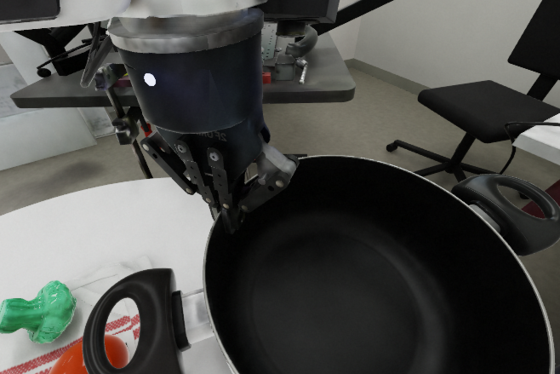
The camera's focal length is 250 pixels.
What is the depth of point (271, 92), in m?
0.40
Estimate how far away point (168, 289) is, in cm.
17.9
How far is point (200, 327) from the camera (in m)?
0.17
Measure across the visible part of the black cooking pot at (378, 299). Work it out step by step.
Real size: about 29.7 cm
Edges: (115, 283), (547, 313)
Size in the image = sqrt((547 - 115)^2 + (313 - 283)^2) = 433 px
